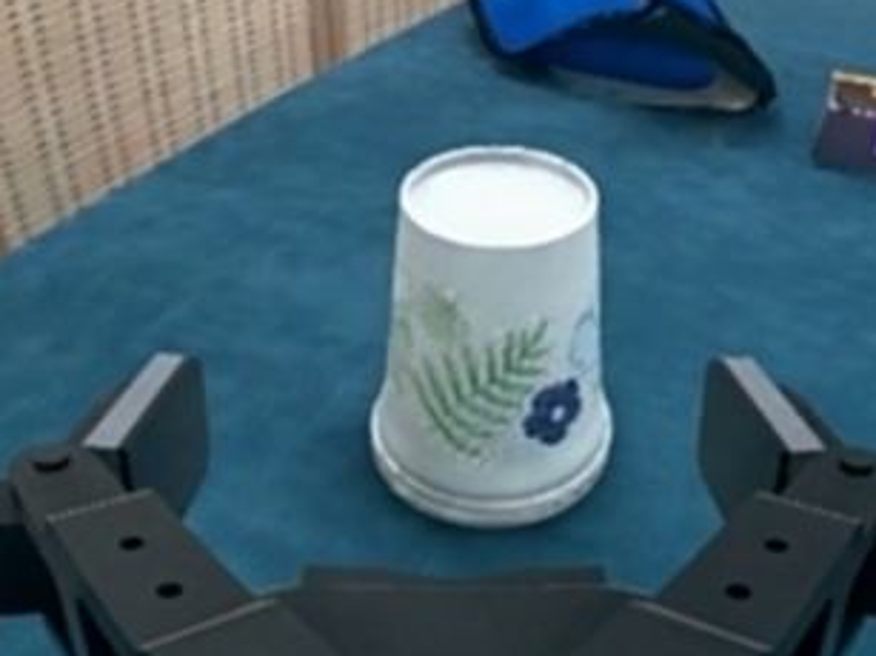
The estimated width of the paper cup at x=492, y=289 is 54 mm.
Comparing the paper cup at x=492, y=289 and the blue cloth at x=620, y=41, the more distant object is the blue cloth.
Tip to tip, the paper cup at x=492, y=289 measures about 100 mm.
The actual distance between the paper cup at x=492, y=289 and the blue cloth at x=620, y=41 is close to 308 mm.
